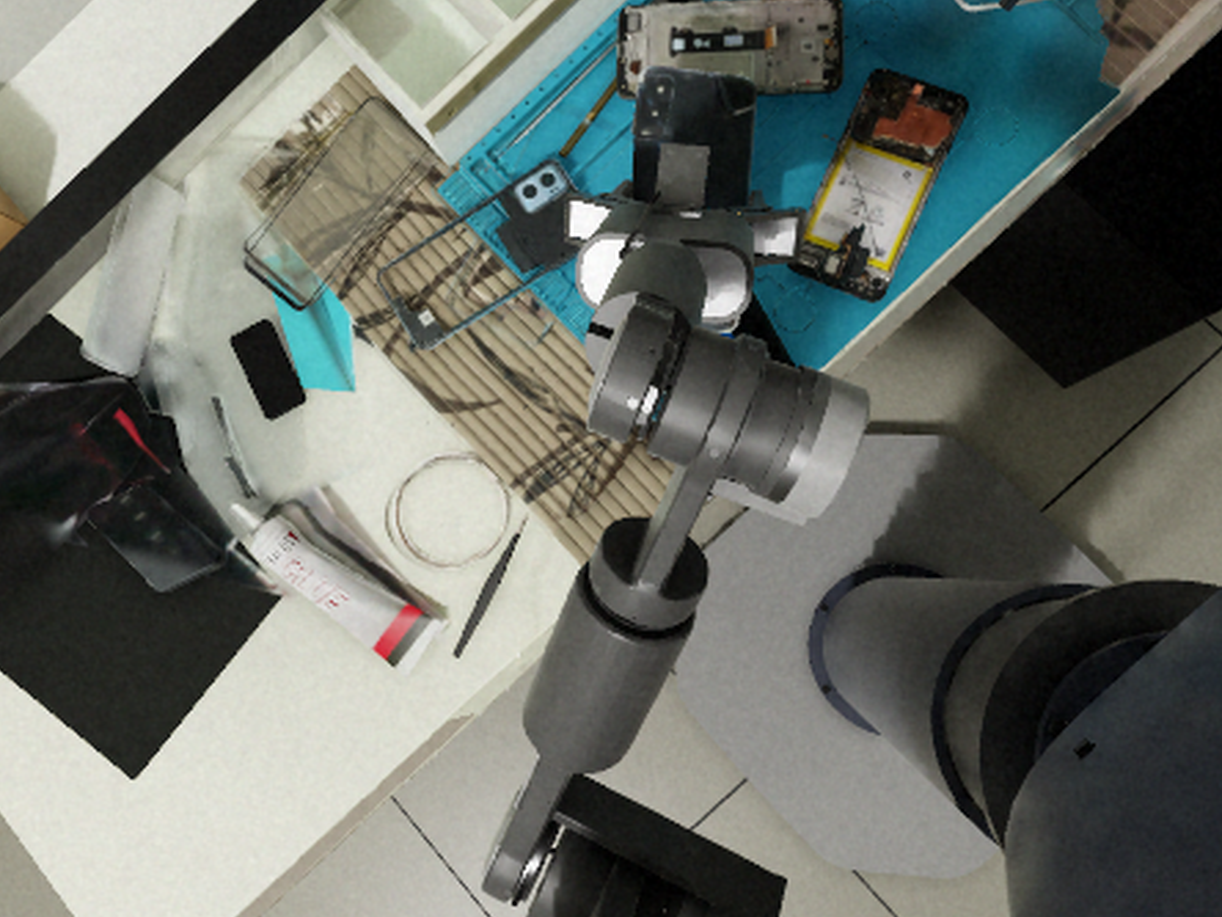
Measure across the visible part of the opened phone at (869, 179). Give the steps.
Real size ≈ 7.1 cm
Endpoints: (831, 162), (924, 204)
Apparent size = √((924 − 831)² + (204 − 162)²) = 102 px
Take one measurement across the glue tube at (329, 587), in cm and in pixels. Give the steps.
Real size ≈ 15.1 cm
Endpoints: (250, 536), (423, 649)
Apparent size = √((423 − 250)² + (649 − 536)²) = 207 px
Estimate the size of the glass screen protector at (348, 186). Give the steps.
Real size ≈ 16.7 cm
Endpoints: (269, 288), (401, 119)
Apparent size = √((401 − 269)² + (288 − 119)²) = 214 px
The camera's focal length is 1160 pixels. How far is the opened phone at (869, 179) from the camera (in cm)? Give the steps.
Depth = focal length × real size ÷ apparent size = 1160 × 7.1 ÷ 102 = 80.7 cm
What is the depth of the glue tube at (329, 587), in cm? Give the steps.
Depth = focal length × real size ÷ apparent size = 1160 × 15.1 ÷ 207 = 84.6 cm
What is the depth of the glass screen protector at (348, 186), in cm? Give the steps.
Depth = focal length × real size ÷ apparent size = 1160 × 16.7 ÷ 214 = 90.5 cm
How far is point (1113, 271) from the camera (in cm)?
113.9
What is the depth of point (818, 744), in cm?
145.0
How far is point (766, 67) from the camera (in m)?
0.84
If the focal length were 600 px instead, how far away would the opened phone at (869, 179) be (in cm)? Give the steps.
Depth = focal length × real size ÷ apparent size = 600 × 7.1 ÷ 102 = 41.8 cm
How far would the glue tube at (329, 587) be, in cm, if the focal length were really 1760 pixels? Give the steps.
Depth = focal length × real size ÷ apparent size = 1760 × 15.1 ÷ 207 = 128.4 cm
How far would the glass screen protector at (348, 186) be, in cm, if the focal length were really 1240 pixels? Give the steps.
Depth = focal length × real size ÷ apparent size = 1240 × 16.7 ÷ 214 = 96.8 cm
